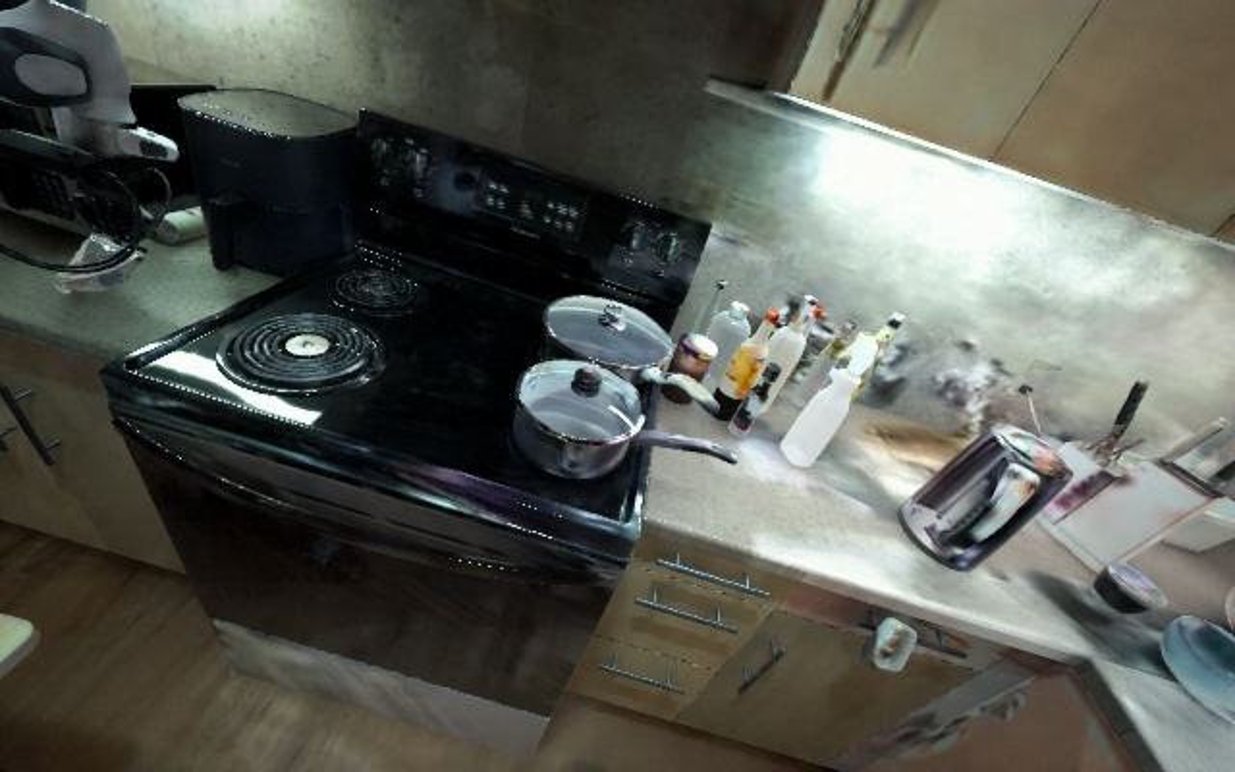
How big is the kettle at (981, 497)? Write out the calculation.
True span ≈ 27.1 cm
Opposite edges: (922, 551), (1044, 442)
Span in the image = √((1044 - 922)² + (551 - 442)²) = 164 px
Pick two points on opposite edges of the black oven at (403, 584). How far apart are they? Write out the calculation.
True span ≈ 74.9 cm
Opposite edges: (156, 508), (588, 641)
Span in the image = √((588 - 156)² + (641 - 508)²) = 452 px
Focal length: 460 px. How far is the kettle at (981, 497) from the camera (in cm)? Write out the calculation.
Depth = focal length × true span / span in the image = 460 × 27.1 / 164 = 76.0 cm
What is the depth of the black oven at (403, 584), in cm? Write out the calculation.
Depth = focal length × true span / span in the image = 460 × 74.9 / 452 = 76.2 cm
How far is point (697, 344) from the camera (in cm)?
95.6
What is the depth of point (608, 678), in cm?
111.1
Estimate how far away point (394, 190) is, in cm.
97.7
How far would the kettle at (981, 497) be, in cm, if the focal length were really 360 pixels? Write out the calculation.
Depth = focal length × true span / span in the image = 360 × 27.1 / 164 = 59.5 cm
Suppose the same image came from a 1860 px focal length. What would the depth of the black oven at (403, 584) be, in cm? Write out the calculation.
Depth = focal length × true span / span in the image = 1860 × 74.9 / 452 = 308.2 cm
